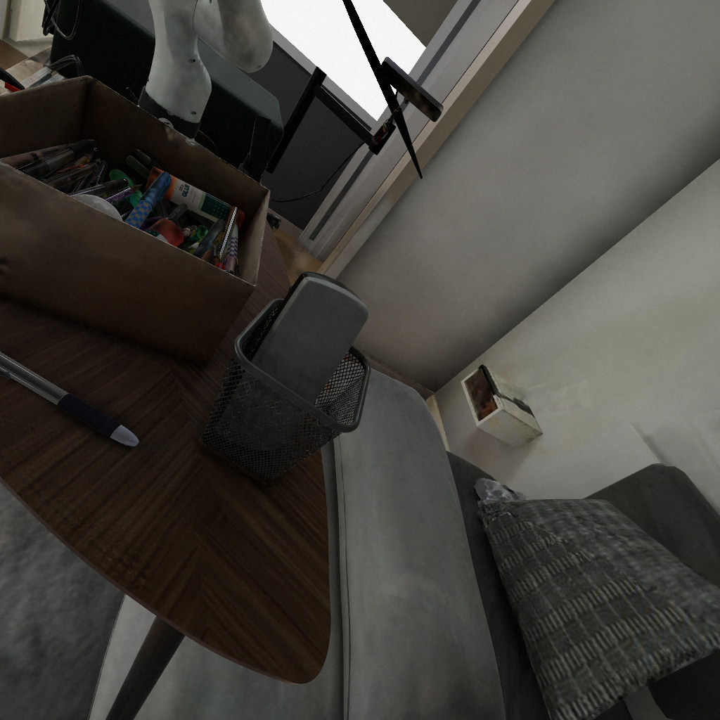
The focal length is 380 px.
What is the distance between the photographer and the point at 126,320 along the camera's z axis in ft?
1.013

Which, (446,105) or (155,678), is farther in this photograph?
(446,105)

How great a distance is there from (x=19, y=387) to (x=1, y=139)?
0.193m

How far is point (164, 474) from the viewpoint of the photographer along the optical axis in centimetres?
26.7

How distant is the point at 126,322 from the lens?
310mm

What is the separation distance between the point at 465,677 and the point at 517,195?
1.877 m

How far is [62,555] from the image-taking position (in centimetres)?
57.3

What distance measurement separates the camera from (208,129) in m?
1.088

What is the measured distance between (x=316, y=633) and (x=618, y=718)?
1.393 m

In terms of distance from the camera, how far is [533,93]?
1.553 m

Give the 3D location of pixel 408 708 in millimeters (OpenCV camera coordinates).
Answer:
(70, 508, 547)

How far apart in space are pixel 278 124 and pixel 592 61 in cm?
131.3

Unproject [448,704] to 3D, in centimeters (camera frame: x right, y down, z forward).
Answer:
(13.9, 54.0, 58.8)

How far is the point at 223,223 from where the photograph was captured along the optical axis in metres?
0.409

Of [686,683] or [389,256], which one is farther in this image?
[389,256]

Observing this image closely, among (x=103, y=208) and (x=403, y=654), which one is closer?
(x=103, y=208)

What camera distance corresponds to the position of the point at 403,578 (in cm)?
63.9

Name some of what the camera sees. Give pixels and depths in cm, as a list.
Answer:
- cushion (610, 624): 83.5 cm
- writing implement (78, 170): 34.0 cm
- eyeglass case (311, 312): 26.9 cm
- mesh pen holder (239, 346): 23.5 cm
